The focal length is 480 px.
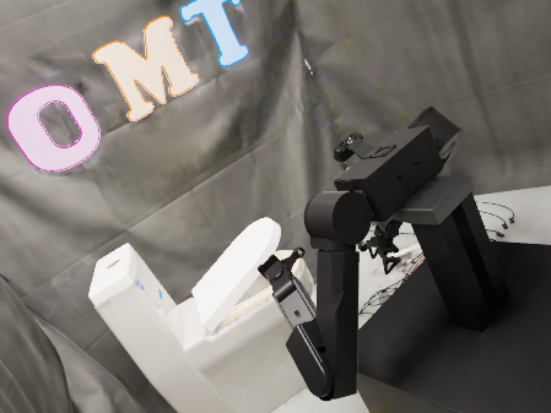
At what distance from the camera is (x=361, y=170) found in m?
1.128

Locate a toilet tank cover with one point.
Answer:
(111, 280)

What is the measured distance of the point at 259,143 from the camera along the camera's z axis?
220.5 centimetres

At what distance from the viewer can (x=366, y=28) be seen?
7.352ft

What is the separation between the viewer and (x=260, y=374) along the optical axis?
1600 millimetres

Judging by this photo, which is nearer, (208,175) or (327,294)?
(327,294)

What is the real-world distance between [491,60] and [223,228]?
4.407ft

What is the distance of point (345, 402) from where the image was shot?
4.999ft

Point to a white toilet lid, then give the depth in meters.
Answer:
(254,248), 1.571 meters

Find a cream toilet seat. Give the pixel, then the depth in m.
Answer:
(255, 300), 1.526 m

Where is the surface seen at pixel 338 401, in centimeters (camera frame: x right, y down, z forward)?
(20.2, 63.0, 154.3)

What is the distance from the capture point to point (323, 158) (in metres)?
2.337

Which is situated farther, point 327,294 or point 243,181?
point 243,181

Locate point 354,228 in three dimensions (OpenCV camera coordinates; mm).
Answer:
(176, 50, 1071)

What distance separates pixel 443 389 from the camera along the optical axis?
1070mm

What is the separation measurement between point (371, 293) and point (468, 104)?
989 mm

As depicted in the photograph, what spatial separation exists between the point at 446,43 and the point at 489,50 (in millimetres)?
187

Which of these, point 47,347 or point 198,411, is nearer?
point 47,347

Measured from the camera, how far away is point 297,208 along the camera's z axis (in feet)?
7.307

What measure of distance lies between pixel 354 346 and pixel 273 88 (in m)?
1.471
